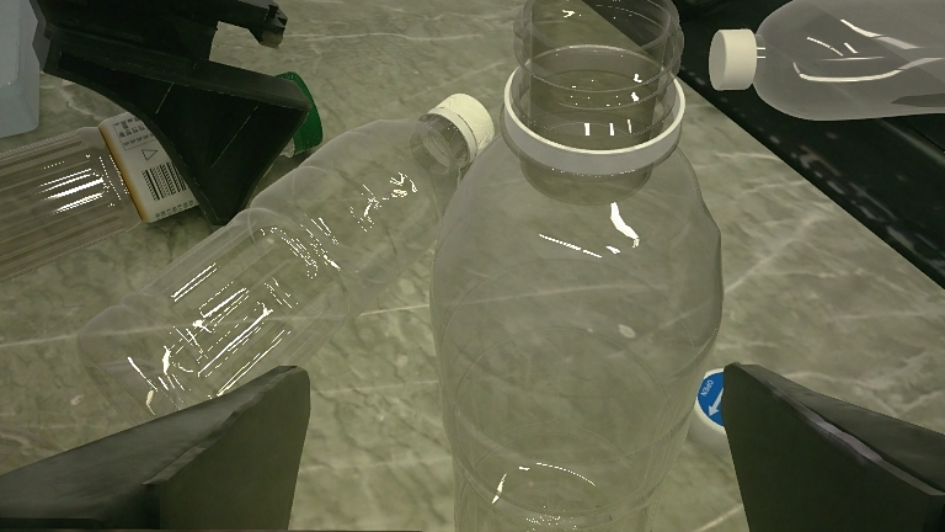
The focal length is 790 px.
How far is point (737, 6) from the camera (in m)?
0.506
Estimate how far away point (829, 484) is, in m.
0.117
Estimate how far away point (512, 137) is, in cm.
13.4
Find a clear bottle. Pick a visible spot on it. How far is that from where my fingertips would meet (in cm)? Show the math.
Where the fingertips would meet: pixel (511, 435), depth ≈ 16.4 cm
Clear bottle: pixel (542, 283), depth ≈ 13.9 cm
Forward = object depth - fingertip depth = 13.9 - 16.4 = -2.5 cm
Right of the fingertips ≈ 0.4 cm
Down from the fingertips ≈ -3.2 cm
Distance = sqrt(forward^2 + right^2 + down^2) = sqrt((-2.5)^2 + 0.4^2 + (-3.2)^2) = 4.1 cm
